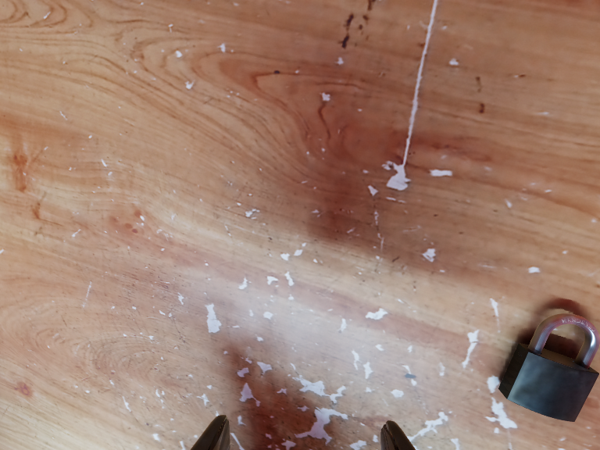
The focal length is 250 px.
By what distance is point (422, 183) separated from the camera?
0.129m

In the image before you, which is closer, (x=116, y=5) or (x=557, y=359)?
(x=557, y=359)

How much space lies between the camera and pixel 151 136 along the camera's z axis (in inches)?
5.87

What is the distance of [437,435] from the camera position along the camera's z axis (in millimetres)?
145

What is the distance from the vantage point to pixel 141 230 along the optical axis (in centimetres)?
15.8

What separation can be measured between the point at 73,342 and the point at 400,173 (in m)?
0.248

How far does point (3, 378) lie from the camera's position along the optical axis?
0.193 meters

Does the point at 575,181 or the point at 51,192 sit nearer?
the point at 575,181

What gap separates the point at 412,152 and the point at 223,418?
0.138 meters

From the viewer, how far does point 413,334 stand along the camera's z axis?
13.9 cm

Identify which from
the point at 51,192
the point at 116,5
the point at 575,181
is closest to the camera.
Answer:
the point at 575,181

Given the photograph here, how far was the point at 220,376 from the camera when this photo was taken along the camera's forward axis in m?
0.162

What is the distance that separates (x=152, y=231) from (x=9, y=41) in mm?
150

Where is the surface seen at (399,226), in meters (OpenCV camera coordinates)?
(0.054, 0.001, 0.133)

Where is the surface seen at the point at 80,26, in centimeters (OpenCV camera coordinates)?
(-13.0, -11.8, 14.7)

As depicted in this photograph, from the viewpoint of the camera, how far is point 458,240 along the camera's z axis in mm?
130

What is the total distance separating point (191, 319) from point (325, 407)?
0.101 meters
